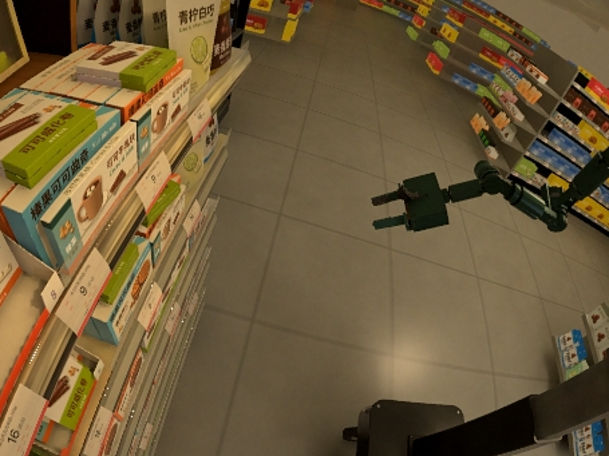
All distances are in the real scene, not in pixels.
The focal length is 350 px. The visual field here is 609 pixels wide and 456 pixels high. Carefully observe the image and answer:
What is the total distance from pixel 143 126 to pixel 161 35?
0.23 m

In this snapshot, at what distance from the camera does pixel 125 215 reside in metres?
0.36

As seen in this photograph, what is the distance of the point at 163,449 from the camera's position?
114.8 centimetres

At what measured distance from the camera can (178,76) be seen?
42.6 centimetres

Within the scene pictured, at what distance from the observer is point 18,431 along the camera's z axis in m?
0.18

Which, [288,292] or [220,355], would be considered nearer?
[220,355]

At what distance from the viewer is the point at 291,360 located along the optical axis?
1.62m

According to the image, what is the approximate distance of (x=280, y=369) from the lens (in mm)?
1567

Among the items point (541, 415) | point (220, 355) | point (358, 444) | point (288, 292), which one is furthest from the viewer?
point (288, 292)

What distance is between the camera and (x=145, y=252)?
0.53 metres

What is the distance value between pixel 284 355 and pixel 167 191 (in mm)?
1266

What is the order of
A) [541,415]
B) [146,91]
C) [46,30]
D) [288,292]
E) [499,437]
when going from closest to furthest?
1. [146,91]
2. [46,30]
3. [541,415]
4. [499,437]
5. [288,292]

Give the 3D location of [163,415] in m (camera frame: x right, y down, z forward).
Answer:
(-0.536, 0.734, 1.128)

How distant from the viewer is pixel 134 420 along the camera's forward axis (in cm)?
63.1

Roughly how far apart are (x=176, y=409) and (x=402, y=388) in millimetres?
1154

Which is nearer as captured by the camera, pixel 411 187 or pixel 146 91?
pixel 146 91

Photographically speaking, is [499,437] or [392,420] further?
[392,420]

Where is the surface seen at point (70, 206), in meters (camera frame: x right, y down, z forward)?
(-0.202, -0.019, 0.250)

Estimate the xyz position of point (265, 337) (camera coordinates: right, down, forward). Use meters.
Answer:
(-0.190, 0.549, 1.658)

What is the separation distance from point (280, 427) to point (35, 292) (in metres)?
1.41

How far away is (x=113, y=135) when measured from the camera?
0.31 metres

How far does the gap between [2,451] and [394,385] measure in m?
1.80

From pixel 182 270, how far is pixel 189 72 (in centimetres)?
61.9
